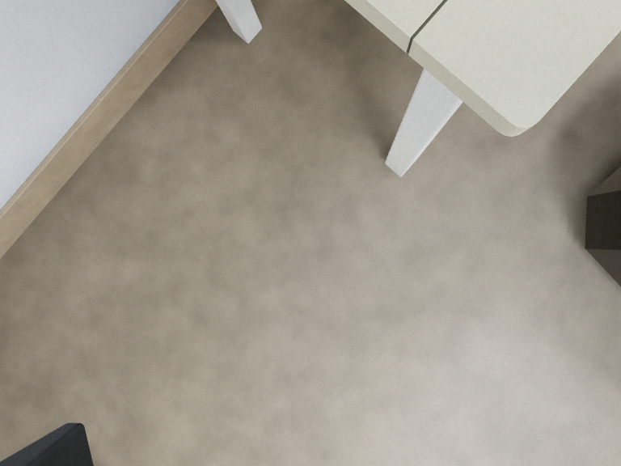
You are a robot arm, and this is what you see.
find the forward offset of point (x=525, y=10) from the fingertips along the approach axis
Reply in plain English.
In the pointing direction, the distance still to close between the jaws and point (x=525, y=10) is 24.2 centimetres.
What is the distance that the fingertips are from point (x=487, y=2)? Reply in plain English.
The gap between the jaw tips and point (x=487, y=2) is about 26.2 centimetres.
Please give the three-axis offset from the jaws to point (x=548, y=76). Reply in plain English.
The fingertips will meet point (x=548, y=76) after a gripper-frame move of 10.0 centimetres right, 3.3 centimetres up and 22.8 centimetres forward.
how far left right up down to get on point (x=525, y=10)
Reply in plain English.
To face point (x=525, y=10) head-on, the hand should translate 8.8 centimetres right and 6.3 centimetres up.
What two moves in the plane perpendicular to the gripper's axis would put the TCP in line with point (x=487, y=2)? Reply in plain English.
The alignment correction needed for point (x=487, y=2) in the end effector's frame is 6.9 centimetres right and 6.7 centimetres up.
